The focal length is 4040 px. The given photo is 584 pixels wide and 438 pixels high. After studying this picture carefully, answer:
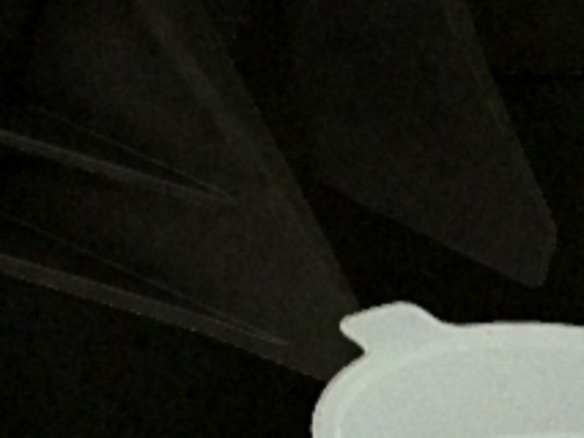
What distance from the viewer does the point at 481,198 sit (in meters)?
0.774

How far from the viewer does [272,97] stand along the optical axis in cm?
79.5

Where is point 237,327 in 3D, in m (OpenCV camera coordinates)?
(-0.010, 0.019, 0.711)

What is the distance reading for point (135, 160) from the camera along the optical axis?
0.710 metres

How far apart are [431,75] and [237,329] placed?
0.286 feet

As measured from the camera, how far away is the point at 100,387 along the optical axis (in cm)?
94.4

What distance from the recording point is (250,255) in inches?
27.84

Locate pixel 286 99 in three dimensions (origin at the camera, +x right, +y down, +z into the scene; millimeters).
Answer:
(-1, -23, 793)

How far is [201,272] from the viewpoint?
71.2cm

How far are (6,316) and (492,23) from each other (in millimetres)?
136

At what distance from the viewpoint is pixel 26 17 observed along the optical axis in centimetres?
70.9

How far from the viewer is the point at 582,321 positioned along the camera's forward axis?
0.925 m

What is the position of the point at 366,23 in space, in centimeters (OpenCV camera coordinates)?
(1.4, -3.8, 78.0)

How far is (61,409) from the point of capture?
0.948 m
